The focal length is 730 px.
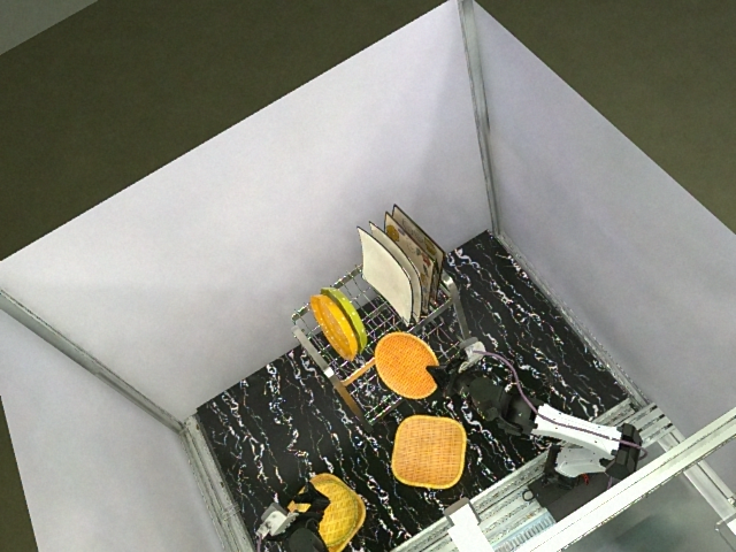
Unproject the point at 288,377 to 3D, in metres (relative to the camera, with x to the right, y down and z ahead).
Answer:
(-0.252, 0.321, 2.314)

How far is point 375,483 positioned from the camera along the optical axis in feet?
6.830

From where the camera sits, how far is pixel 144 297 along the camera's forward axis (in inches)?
73.58

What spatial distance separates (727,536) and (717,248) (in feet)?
2.994

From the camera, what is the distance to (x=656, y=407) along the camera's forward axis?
2.012 metres

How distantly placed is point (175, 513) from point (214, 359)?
473mm

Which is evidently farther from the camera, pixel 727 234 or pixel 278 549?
pixel 278 549

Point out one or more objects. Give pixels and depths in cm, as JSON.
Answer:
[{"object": "yellow orange plate", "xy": [330, 322], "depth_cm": 193.3}, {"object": "small orange woven plate", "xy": [398, 355], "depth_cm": 181.7}, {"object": "metal dish rack", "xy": [343, 383], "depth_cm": 186.3}, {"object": "white plate", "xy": [385, 273], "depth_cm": 191.9}]

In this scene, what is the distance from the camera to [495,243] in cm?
238.8

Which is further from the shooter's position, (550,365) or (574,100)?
(550,365)

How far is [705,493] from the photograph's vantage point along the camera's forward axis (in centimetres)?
187.7

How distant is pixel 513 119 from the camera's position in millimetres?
1812

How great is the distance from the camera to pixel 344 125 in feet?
5.838

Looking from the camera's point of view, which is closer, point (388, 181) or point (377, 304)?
point (388, 181)

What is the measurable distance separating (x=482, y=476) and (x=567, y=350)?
449 mm

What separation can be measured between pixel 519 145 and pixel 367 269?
514 mm

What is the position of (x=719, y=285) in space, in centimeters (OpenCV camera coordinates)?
(64.5, 1.8, 134.9)

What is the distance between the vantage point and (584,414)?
2046 mm
